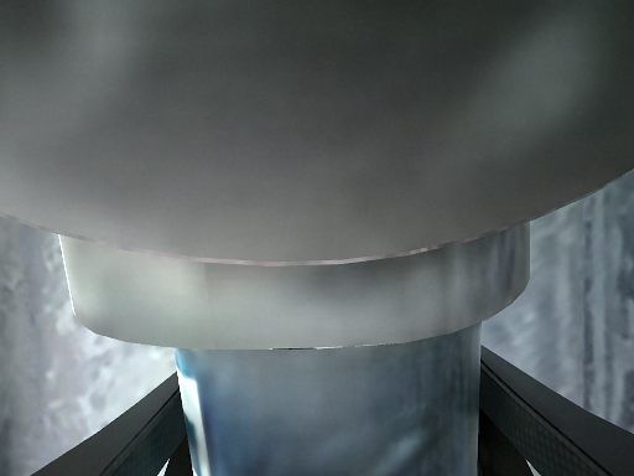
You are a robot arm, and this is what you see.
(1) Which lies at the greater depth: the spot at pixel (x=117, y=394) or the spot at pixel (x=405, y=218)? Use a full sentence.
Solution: Of the pair the spot at pixel (x=117, y=394) and the spot at pixel (x=405, y=218), the one farther out is the spot at pixel (x=117, y=394).
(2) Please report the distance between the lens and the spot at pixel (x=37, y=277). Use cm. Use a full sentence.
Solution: From the viewpoint of this photo, the spot at pixel (x=37, y=277) is 20.9 cm away.
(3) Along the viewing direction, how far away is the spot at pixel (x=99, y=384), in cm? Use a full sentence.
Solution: The spot at pixel (x=99, y=384) appears at a camera distance of 20.9 cm.
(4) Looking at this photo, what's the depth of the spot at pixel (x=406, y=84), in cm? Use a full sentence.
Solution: From the lens, the spot at pixel (x=406, y=84) is about 2.1 cm away.
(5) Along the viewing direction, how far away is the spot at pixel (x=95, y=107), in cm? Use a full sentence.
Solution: The range from the camera to the spot at pixel (x=95, y=107) is 2.0 cm.
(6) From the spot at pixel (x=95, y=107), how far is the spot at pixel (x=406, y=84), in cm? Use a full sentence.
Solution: Measured point to point, the spot at pixel (x=95, y=107) and the spot at pixel (x=406, y=84) are 1.7 cm apart.
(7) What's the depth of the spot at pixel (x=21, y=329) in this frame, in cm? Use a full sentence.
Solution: The camera's distance to the spot at pixel (x=21, y=329) comes out to 21.0 cm.
